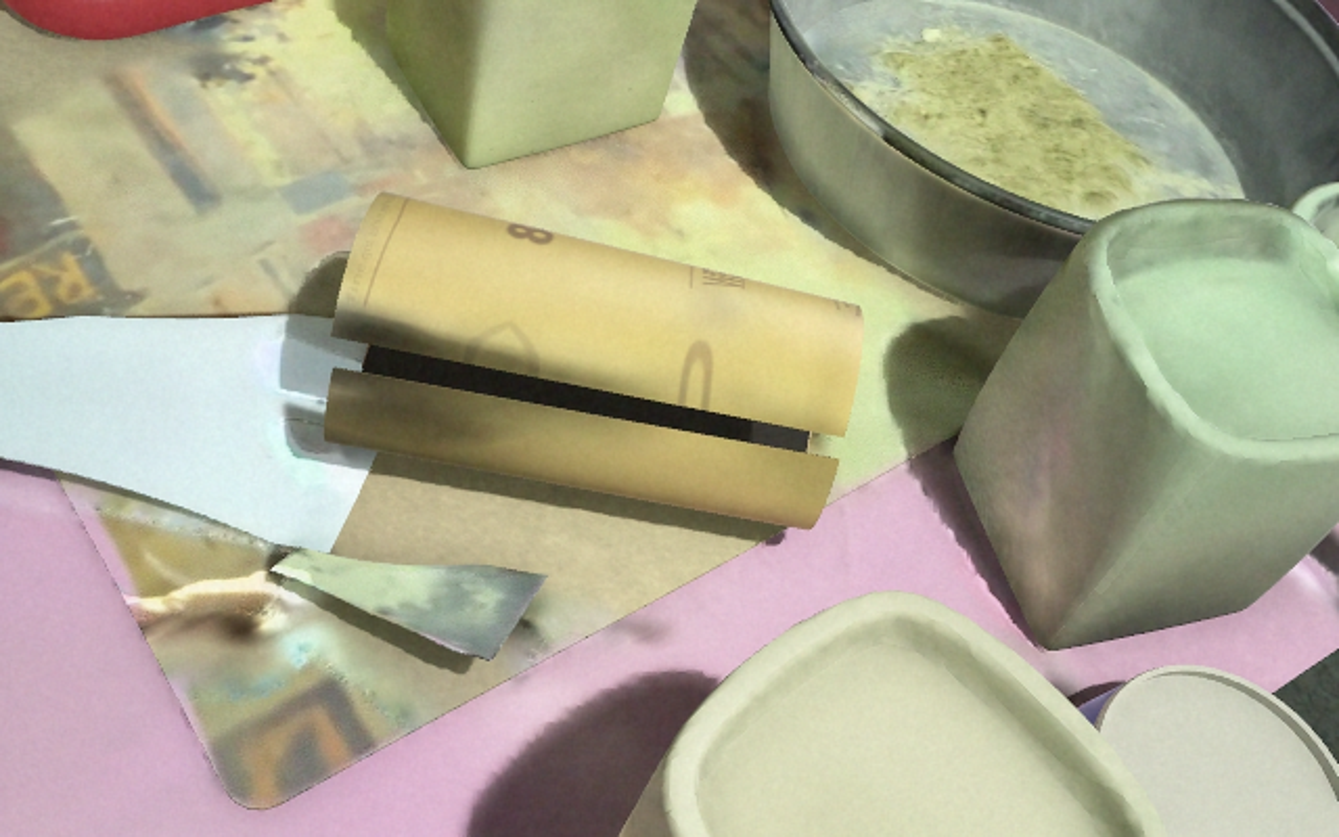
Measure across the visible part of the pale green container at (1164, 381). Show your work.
Actual span ~ 12.0 cm
Opposite edges: (1146, 203), (1146, 631)
Span in the image = 631 - 203 = 428 px
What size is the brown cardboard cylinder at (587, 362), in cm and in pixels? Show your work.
Actual span ~ 13.5 cm
Opposite edges: (334, 312), (849, 415)
Span in the image = sqrt((849 - 334)**2 + (415 - 312)**2) = 525 px
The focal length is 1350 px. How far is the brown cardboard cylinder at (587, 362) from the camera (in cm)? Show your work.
Depth = focal length * actual span / span in the image = 1350 * 13.5 / 525 = 34.7 cm
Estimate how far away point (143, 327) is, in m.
0.39
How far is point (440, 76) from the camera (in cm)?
45.1
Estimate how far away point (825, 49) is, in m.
0.54
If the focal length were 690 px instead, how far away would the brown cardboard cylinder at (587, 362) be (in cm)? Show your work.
Depth = focal length * actual span / span in the image = 690 * 13.5 / 525 = 17.7 cm
